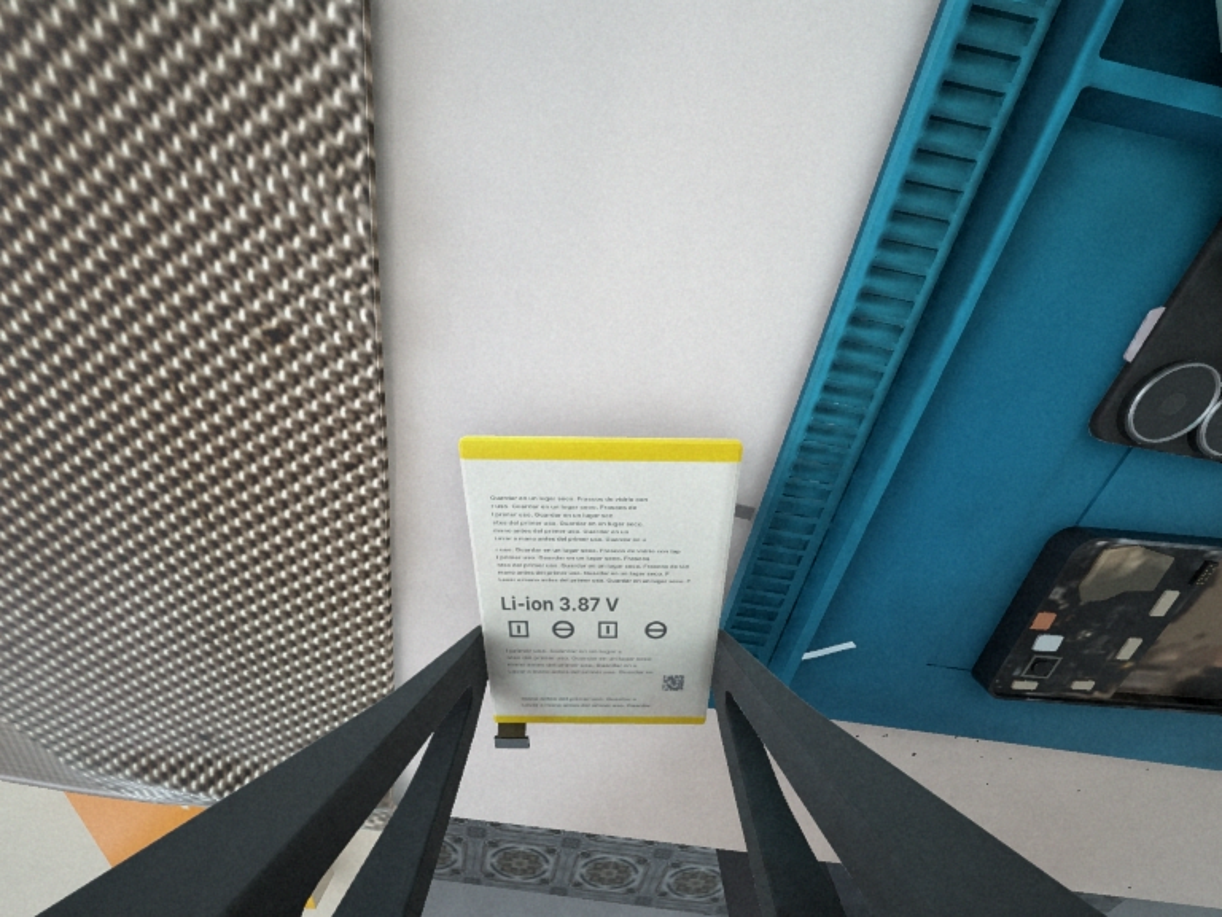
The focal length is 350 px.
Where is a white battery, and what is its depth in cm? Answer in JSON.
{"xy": [626, 585], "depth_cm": 9.1}
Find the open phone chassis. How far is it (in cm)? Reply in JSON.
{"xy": [1162, 629], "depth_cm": 13.1}
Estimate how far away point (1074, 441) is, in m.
0.114
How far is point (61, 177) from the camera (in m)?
0.092
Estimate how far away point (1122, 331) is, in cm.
10.1
